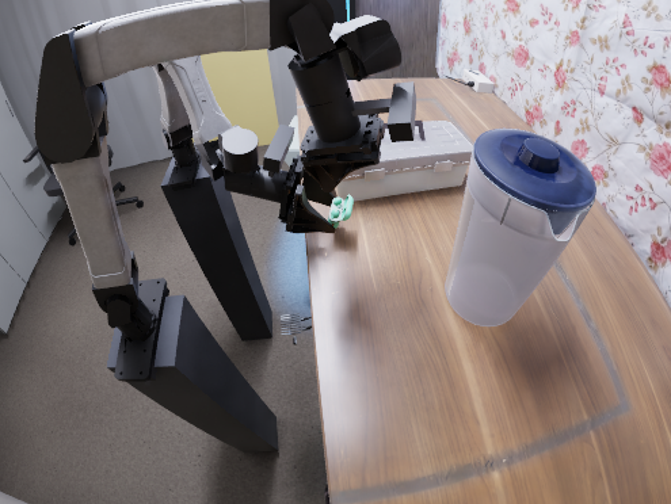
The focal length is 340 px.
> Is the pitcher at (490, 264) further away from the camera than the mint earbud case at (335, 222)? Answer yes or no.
no
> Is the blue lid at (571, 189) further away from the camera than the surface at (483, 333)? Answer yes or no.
no
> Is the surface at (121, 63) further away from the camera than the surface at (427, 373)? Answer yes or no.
no
